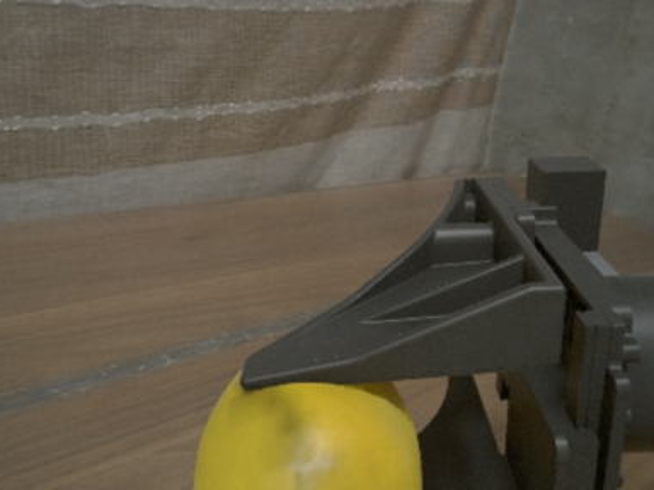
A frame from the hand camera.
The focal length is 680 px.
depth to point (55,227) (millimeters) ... 646
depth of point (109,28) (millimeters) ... 630
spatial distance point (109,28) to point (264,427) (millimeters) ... 562
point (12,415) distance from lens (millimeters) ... 398
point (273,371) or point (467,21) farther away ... point (467,21)
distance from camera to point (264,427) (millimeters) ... 157
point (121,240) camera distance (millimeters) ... 640
